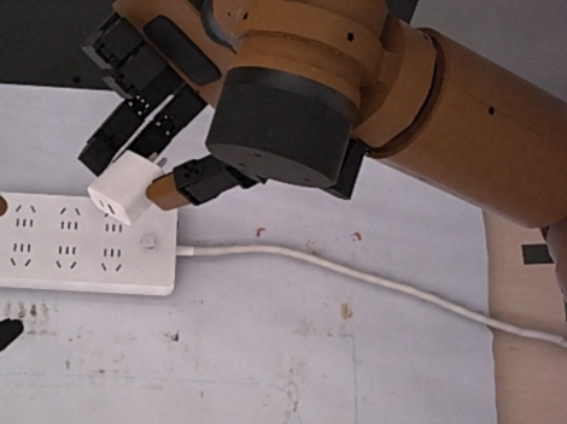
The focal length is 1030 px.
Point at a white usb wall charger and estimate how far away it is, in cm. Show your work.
Pixel: (121, 202)
Edges: (105, 211), (153, 163)
Size in the image = sqrt((153 - 105)^2 + (211 - 163)^2) = 68 px
Physical size ≈ 5.6 cm
Depth = focal length * physical size / size in the image = 1030 * 5.6 / 68 = 84.8 cm
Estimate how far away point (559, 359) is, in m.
0.999
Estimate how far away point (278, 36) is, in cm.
55.8
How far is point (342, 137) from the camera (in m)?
0.564
